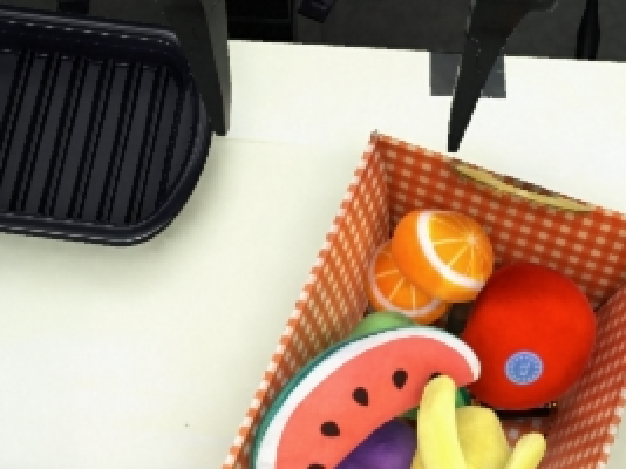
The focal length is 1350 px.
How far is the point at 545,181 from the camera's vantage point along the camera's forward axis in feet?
2.804

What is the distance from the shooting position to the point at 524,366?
2.379 ft

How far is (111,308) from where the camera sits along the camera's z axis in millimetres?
823

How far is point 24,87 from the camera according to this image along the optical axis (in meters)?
0.885

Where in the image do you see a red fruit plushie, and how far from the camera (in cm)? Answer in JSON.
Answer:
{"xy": [547, 345], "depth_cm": 72.2}

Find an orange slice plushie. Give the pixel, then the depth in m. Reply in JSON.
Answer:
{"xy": [465, 263], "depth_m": 0.737}

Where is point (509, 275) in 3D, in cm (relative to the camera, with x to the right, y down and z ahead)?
(10.9, 2.3, 74.0)

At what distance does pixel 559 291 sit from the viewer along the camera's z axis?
73.1 centimetres

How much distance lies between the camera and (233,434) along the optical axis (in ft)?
2.584

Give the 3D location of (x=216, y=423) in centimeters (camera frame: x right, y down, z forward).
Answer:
(-5.5, 11.0, 79.1)

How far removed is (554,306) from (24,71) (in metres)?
0.380

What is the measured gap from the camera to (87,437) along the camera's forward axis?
0.789m

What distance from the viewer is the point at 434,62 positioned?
893 millimetres
